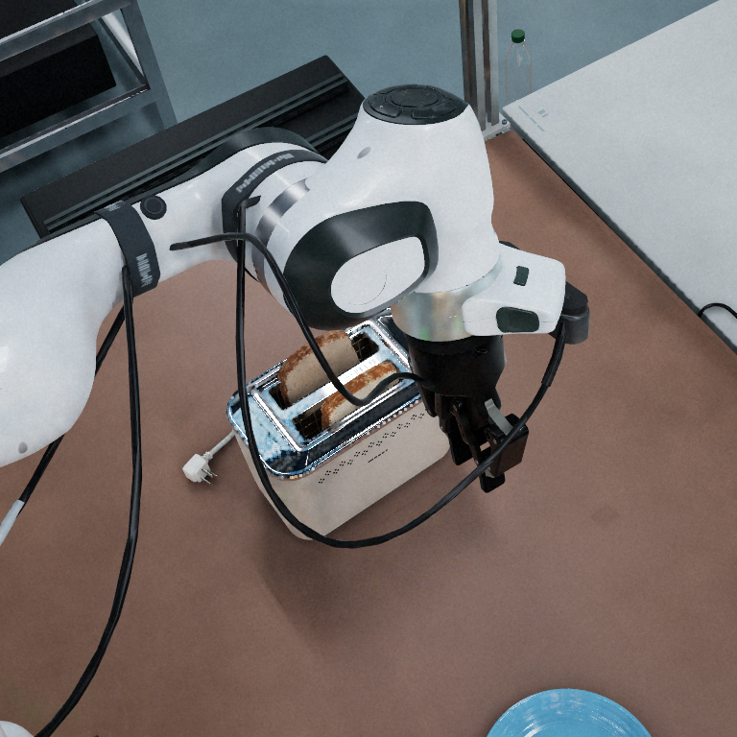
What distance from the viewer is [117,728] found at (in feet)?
4.315

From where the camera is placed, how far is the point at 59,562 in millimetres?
1446

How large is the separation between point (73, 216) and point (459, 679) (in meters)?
1.263

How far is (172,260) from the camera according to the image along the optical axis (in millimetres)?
808

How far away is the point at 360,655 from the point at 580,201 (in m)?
0.756

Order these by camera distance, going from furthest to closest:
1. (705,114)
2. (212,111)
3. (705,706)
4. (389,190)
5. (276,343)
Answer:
(212,111)
(705,114)
(276,343)
(705,706)
(389,190)

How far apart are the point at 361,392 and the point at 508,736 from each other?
409mm

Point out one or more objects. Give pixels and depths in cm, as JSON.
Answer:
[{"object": "white power cord", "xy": [196, 468], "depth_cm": 147.1}, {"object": "water bottle", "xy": [523, 67], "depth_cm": 271.8}]

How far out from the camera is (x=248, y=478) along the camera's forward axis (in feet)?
4.871

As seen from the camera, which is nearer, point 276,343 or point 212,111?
point 276,343

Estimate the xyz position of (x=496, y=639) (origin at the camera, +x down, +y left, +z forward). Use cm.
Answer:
(31.4, -14.8, 132.5)

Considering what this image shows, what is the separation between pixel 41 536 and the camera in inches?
57.86

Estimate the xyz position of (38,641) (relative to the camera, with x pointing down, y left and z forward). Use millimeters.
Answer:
(331, 400, 1388)

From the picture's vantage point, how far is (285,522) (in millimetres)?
1407

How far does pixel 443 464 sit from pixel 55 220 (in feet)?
3.499

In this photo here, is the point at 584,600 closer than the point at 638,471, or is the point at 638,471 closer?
the point at 584,600

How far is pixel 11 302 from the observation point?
2.185ft

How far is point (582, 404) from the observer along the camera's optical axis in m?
1.492
